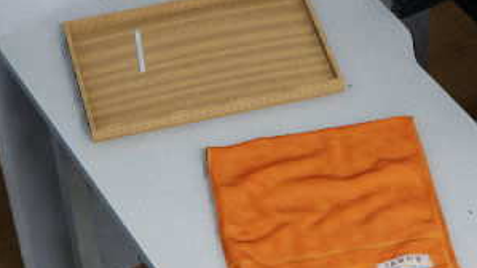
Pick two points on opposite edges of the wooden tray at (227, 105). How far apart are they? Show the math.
True size ≈ 40.0 cm
Edges: (97, 133), (344, 82)
Apparent size = √((344 - 97)² + (133 - 82)²) = 252 px
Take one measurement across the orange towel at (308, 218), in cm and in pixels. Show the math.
True size ≈ 33.4 cm
Edges: (218, 234), (438, 197)
Apparent size = √((438 - 218)² + (234 - 197)²) = 223 px
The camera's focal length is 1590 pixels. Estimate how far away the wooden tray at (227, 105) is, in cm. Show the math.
Depth = focal length × true size / apparent size = 1590 × 40.0 / 252 = 252.4 cm
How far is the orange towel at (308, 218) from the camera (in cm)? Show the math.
Depth = focal length × true size / apparent size = 1590 × 33.4 / 223 = 238.1 cm
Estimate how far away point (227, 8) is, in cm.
267.8
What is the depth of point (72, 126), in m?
2.516
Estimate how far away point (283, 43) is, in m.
2.617
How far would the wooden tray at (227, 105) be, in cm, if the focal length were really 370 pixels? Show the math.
Depth = focal length × true size / apparent size = 370 × 40.0 / 252 = 58.7 cm
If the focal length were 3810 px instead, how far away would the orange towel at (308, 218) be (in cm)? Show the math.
Depth = focal length × true size / apparent size = 3810 × 33.4 / 223 = 570.6 cm
